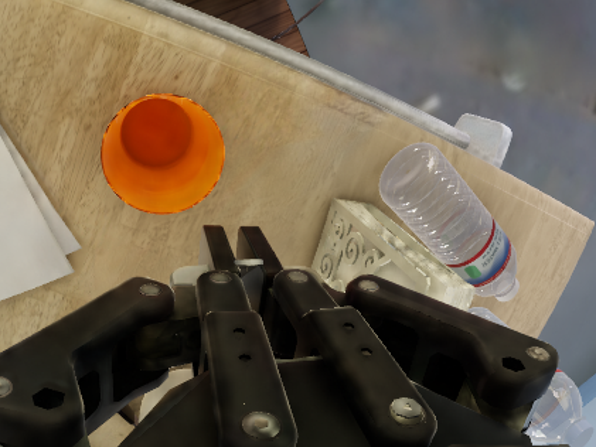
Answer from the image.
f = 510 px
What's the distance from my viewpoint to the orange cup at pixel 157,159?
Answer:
377 millimeters
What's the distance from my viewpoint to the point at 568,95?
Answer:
1608 millimeters
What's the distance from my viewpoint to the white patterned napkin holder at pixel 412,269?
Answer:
319 millimeters
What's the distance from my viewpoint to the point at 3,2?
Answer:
301 millimeters
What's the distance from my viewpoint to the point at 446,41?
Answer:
1396 millimeters
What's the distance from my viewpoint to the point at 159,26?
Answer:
348 millimeters
